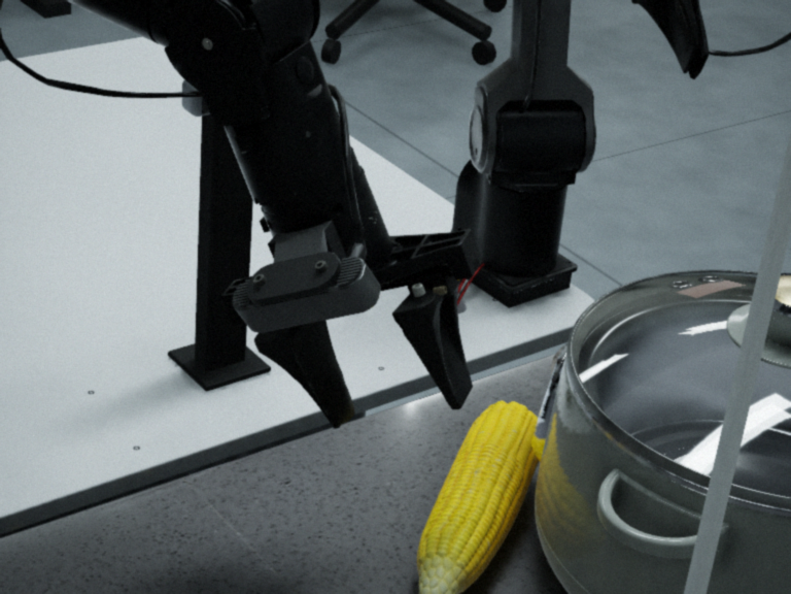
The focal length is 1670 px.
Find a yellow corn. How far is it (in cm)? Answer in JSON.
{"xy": [490, 464], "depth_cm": 97.5}
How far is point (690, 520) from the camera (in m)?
0.830
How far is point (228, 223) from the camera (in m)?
1.236
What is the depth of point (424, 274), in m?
0.865
